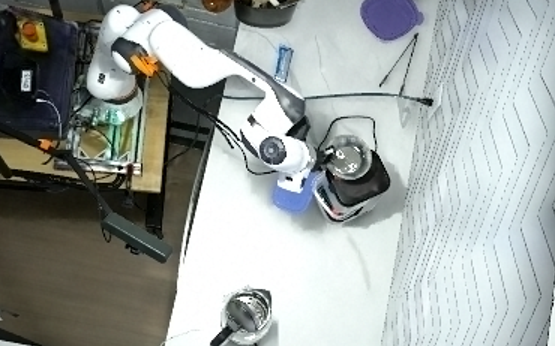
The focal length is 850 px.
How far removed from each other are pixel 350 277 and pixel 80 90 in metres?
1.046

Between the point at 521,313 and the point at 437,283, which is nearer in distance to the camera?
the point at 521,313

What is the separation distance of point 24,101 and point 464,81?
1.312 metres

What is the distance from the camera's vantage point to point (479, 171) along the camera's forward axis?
1858 mm

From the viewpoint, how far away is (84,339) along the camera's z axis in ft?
11.084

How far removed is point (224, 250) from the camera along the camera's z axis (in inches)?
102.17

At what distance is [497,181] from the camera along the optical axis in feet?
5.572

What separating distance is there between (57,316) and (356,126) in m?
1.486

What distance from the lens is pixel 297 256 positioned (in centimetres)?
260.8

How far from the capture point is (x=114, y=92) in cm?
248.2

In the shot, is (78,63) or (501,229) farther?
(78,63)

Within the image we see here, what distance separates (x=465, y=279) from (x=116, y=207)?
2.059 meters

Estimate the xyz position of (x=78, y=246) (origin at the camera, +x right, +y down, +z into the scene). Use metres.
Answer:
(-0.803, 0.299, 3.477)

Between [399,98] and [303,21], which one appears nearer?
[399,98]

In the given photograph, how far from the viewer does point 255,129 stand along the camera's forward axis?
2083mm

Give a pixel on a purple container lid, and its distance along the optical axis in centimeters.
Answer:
(384, 15), 279.3 centimeters

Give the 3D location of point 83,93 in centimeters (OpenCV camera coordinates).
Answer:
(-61.9, -25.2, 276.9)

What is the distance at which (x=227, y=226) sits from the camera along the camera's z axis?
2.616 meters
